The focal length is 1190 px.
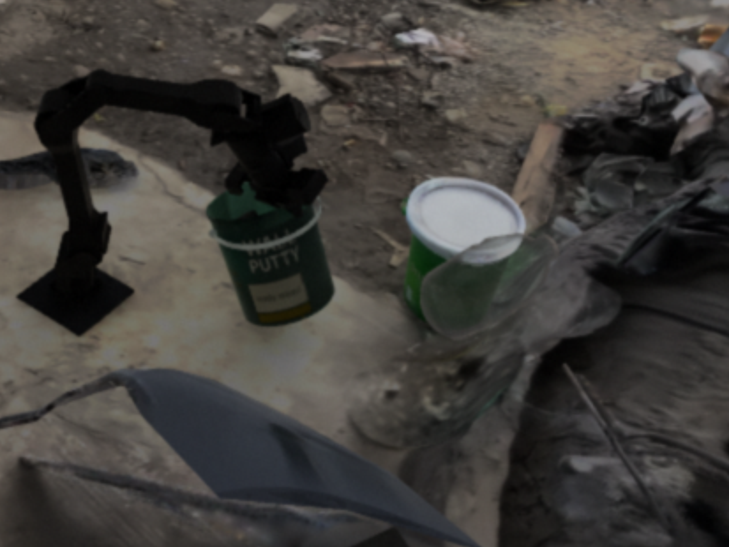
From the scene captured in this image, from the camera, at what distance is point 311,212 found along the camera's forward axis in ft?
6.494

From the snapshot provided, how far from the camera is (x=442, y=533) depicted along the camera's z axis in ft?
4.885

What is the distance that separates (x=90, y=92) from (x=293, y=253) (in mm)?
429

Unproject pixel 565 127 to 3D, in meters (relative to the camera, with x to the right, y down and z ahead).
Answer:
(0.448, -0.325, 2.642)

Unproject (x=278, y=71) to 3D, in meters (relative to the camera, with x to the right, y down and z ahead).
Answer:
(-0.203, -0.471, 2.748)

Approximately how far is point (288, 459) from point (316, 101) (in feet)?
4.612

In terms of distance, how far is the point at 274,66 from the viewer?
2.763 m

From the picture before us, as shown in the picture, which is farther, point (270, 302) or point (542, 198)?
point (542, 198)

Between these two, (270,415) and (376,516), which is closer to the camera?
(376,516)

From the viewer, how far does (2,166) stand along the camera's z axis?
7.189ft

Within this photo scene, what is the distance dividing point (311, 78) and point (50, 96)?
1.052 metres

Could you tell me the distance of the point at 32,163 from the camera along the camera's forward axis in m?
2.227

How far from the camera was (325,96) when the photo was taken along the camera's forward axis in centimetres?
271.3

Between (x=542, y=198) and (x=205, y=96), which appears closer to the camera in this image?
(x=205, y=96)

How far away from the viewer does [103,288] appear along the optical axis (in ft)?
6.798

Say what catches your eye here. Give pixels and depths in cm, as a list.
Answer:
- blue-grey panel (205, 434): 139.3 cm
- dark green pail (288, 281): 196.6 cm

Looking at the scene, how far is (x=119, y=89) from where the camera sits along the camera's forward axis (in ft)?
5.708

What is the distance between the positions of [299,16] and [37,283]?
1.181 m
